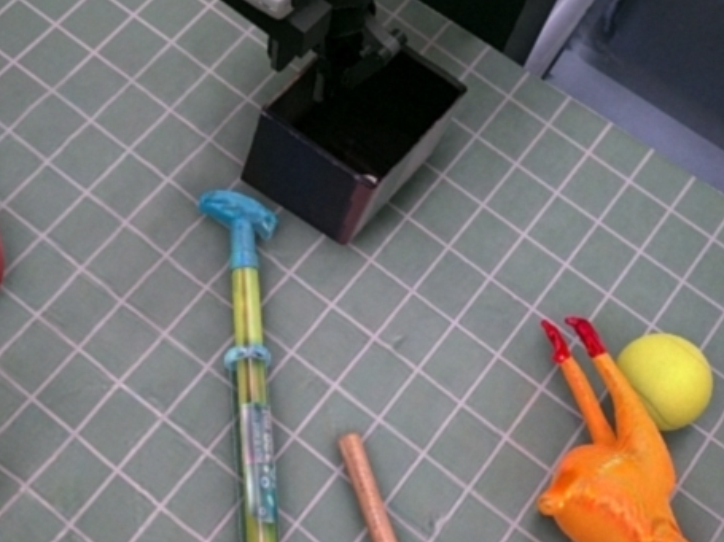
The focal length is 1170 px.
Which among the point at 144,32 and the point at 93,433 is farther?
the point at 144,32

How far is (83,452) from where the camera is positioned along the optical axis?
2.554ft

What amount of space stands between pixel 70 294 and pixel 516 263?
33.0 centimetres

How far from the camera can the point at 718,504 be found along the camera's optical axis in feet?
2.740

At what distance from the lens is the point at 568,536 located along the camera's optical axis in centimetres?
80.9

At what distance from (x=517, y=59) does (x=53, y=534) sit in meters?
0.737

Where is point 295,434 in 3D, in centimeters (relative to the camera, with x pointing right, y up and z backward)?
(-4.6, -11.3, -80.7)

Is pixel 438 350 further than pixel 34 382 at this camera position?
Yes

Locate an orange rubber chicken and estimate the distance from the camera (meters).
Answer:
(616, 503), 0.754 meters

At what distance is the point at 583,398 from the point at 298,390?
0.198 m

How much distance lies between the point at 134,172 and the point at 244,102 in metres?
0.105

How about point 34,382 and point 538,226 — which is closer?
point 34,382

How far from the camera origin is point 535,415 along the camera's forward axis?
0.840 m

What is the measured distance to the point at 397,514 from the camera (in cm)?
79.6

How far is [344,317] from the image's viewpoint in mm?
847

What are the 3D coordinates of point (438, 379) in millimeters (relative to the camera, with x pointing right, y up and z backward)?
(54, -77, -840)

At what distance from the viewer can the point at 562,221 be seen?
0.908 metres

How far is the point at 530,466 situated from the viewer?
2.704 ft
